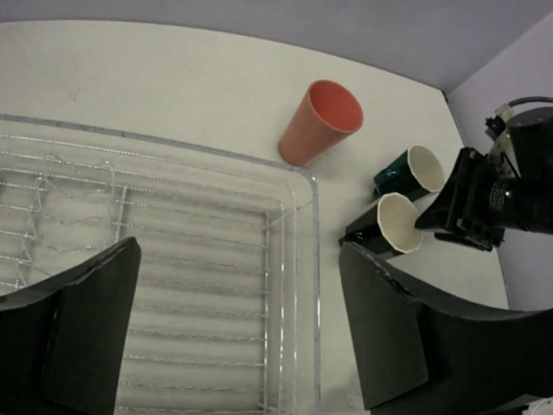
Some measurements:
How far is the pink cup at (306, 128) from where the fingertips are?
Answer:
The gap is 35.7 cm.
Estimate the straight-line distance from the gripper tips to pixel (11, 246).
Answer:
Pixel (11, 246) is 36.7 cm away.
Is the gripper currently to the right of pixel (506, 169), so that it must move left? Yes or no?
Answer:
no
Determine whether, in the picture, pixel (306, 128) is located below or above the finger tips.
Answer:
Pixel (306, 128) appears above the finger tips in the picture.
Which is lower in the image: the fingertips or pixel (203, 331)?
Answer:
Pixel (203, 331) is lower in the image.
